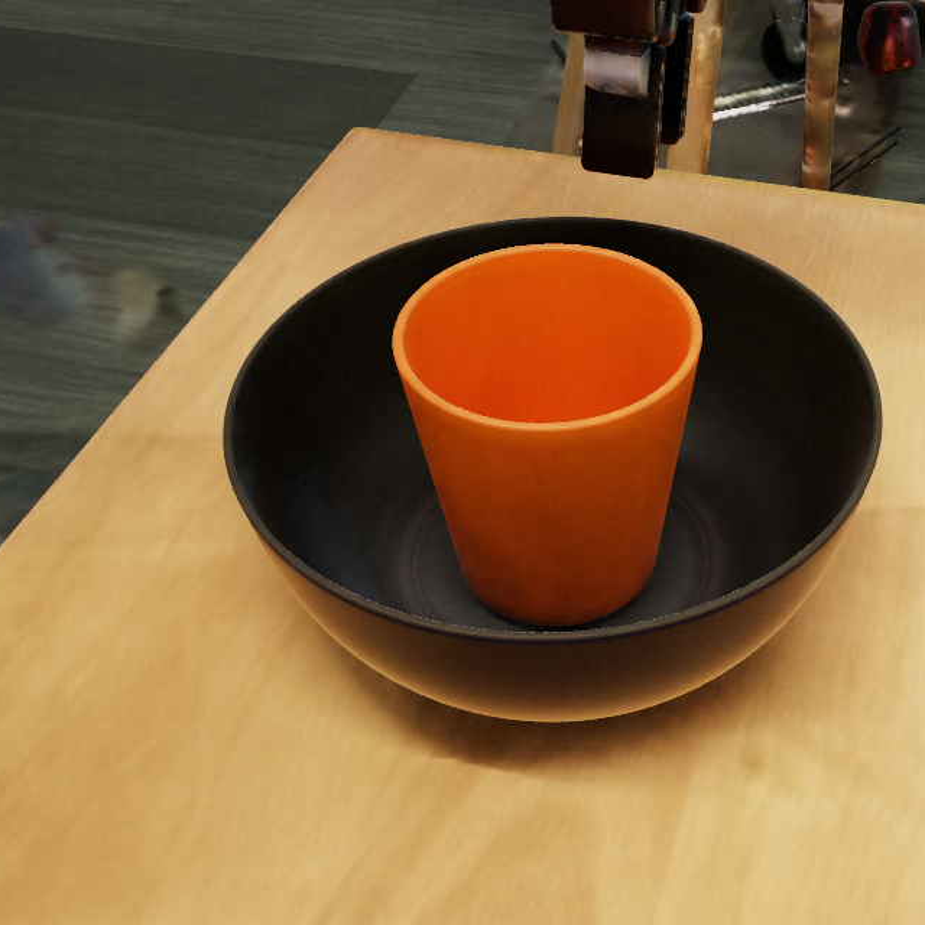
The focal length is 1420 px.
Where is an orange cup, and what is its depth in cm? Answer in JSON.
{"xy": [554, 432], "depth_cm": 32.9}
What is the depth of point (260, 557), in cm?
42.2
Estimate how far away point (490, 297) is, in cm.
38.7
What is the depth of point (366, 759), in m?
0.37
